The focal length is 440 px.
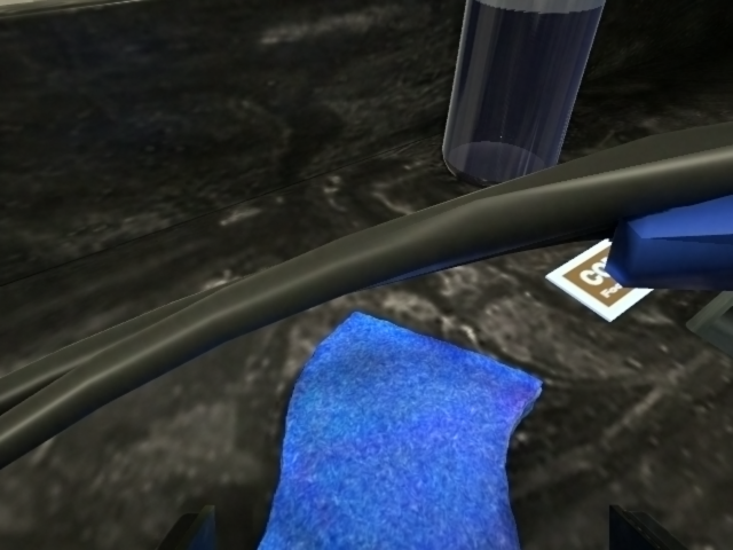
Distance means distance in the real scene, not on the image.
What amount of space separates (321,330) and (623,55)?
389 millimetres

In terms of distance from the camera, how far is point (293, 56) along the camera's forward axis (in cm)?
21.5

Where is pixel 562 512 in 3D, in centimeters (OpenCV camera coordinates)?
(5.8, 7.0, 12.9)

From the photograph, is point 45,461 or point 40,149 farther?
point 40,149

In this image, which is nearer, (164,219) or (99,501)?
(99,501)

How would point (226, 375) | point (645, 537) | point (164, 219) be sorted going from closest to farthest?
1. point (645, 537)
2. point (226, 375)
3. point (164, 219)

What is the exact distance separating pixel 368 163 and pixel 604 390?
18.4 centimetres

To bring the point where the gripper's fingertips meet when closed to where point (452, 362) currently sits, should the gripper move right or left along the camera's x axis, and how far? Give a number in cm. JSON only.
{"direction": "right", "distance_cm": 1.8}

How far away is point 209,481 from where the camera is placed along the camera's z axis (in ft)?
0.444

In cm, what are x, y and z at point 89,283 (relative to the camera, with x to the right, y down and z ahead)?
(-12.5, 0.4, 19.8)

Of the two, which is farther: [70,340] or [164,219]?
[164,219]

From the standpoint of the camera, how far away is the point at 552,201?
0.030 metres

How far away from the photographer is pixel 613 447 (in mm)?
144

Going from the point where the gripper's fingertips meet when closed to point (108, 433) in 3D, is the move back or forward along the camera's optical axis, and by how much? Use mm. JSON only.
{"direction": "forward", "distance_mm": 39}

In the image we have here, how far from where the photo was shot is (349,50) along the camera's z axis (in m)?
0.231

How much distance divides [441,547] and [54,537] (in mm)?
108

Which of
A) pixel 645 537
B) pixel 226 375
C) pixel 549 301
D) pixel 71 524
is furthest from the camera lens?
pixel 549 301

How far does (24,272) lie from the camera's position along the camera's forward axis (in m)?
0.198

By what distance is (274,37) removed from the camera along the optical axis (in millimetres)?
204

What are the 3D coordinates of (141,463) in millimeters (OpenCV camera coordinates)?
(-71, 60, 139)

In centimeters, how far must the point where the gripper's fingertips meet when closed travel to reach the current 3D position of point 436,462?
1.7

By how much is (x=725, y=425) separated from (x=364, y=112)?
221 mm

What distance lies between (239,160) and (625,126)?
0.272 m

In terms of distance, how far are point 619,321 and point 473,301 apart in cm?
6.0

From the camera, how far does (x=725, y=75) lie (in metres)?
0.394

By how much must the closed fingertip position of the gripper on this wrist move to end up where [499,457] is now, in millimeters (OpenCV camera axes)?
(27, -10, 14)

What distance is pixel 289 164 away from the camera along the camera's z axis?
9.78 inches
